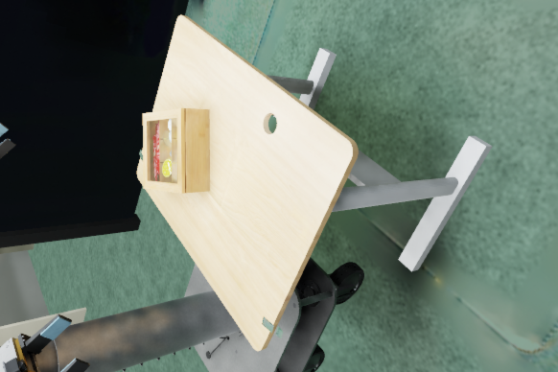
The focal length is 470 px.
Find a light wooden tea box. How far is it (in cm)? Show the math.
Location: (171, 129)
Edge pixels: (176, 108), (176, 192)
Apparent size = 192 − 108 = 84 px
Real size ≈ 22.9 cm
Distance from the camera = focal length × real size / apparent size = 470 × 22.9 / 84 = 128.1 cm
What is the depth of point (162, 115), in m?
1.330
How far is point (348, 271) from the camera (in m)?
1.632
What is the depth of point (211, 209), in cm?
130.6
